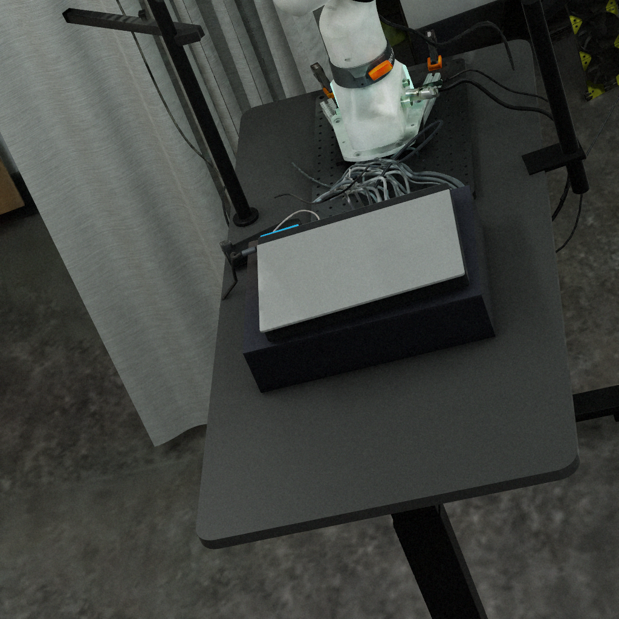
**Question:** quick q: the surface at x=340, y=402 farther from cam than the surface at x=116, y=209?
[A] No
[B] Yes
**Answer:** A

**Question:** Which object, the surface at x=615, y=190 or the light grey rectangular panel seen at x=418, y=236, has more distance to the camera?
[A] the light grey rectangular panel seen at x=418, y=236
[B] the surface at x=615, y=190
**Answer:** B

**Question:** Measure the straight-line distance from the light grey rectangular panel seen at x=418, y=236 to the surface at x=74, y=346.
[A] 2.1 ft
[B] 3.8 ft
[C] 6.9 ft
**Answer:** C

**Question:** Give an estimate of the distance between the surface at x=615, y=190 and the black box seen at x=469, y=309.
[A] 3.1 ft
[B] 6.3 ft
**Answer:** B

